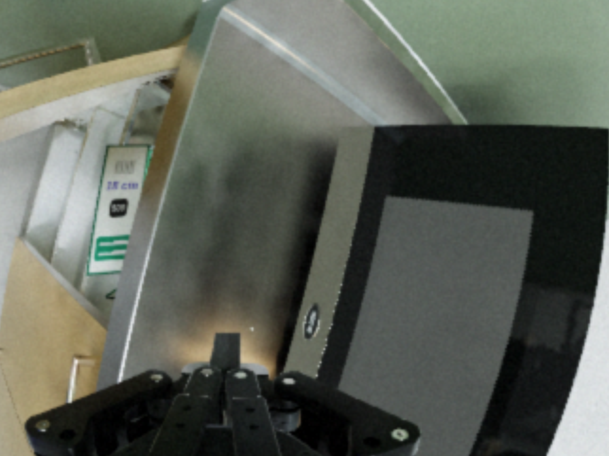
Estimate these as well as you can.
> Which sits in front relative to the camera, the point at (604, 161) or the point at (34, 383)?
The point at (604, 161).
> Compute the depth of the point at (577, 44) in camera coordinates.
253 millimetres.
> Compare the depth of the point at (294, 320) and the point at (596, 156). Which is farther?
The point at (294, 320).
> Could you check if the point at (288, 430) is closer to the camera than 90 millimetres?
No.
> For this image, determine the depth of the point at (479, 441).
255 millimetres.
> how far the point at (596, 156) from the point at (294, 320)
323 millimetres.
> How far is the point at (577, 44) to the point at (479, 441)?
313 millimetres.
